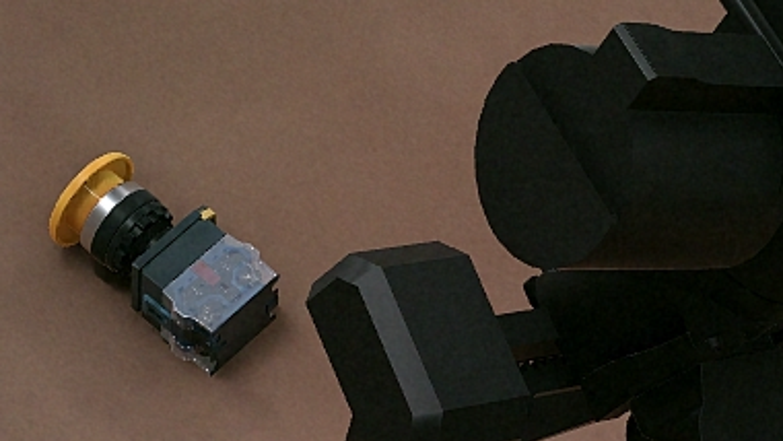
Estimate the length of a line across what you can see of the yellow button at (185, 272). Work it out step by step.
Real size: about 8.3 cm
Edge pixels: (78, 173), (255, 337)
Size in pixels = sqrt((255 - 78)^2 + (337 - 173)^2) = 241 px
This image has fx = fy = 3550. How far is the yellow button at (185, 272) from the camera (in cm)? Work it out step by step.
Distance from the camera = focal length * real size / size in pixels = 3550 * 8.3 / 241 = 122.3 cm
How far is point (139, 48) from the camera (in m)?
1.298
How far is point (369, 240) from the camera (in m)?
1.258
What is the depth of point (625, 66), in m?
0.873
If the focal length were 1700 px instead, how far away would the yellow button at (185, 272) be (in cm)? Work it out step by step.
Distance from the camera = focal length * real size / size in pixels = 1700 * 8.3 / 241 = 58.5 cm
